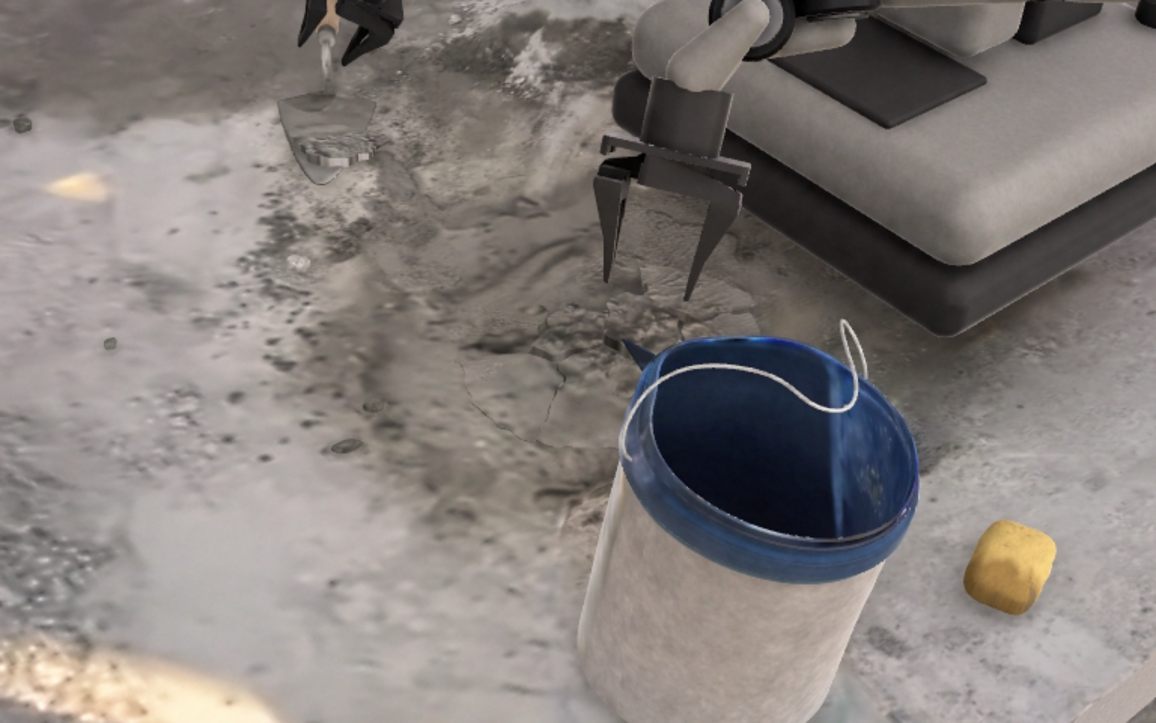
To fit around the yellow sponge, the fingers should spread 0.06 m.
Checking the bucket against the hand trowel, the one with less depth is the bucket.
The distance between the lens and the yellow sponge is 1.34 m.
The bucket located at (711, 526) lies at a distance from the yellow sponge located at (1021, 562) of about 0.40 m.
